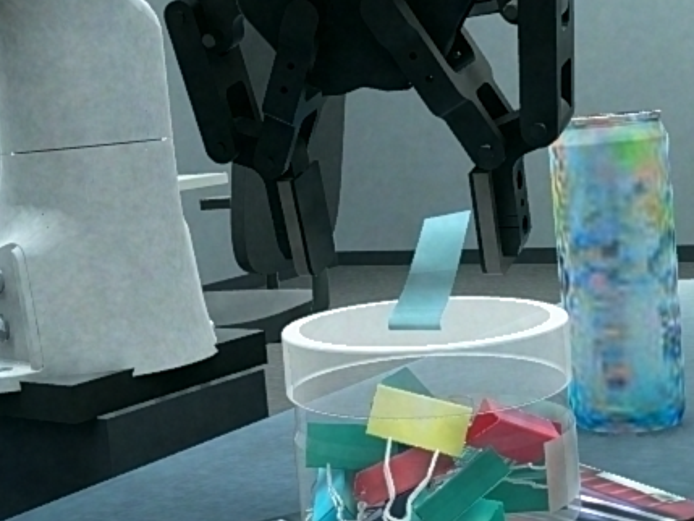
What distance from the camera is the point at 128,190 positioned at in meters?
0.812

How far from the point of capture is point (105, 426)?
775 mm

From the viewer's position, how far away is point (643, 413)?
62.9cm

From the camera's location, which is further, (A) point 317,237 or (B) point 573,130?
(B) point 573,130

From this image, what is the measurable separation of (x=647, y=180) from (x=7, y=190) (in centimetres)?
40.6

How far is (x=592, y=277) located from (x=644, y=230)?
0.104 ft

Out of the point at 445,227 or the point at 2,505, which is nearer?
the point at 445,227

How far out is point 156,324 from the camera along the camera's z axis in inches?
32.16

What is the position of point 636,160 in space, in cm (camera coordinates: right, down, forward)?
(13.2, -4.5, 61.6)

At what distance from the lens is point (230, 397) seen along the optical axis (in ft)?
2.814

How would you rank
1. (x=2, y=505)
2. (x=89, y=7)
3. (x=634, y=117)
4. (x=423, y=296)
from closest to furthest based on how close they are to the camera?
(x=423, y=296), (x=634, y=117), (x=89, y=7), (x=2, y=505)

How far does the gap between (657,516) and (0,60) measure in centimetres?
51.4

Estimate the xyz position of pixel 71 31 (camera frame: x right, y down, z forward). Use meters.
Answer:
(-0.164, -0.136, 0.791)

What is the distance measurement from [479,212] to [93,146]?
43.7 centimetres

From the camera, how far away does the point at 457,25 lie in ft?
1.395

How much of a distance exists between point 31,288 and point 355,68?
16.37 inches

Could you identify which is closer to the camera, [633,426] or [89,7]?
[633,426]

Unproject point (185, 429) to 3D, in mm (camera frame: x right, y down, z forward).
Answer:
(-100, 104, 825)

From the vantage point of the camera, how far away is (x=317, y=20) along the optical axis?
1.400 ft

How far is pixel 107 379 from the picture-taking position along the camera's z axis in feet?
2.585

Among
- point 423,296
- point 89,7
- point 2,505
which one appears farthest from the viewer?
point 2,505

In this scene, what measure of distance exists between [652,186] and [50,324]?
37.2cm

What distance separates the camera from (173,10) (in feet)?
1.487
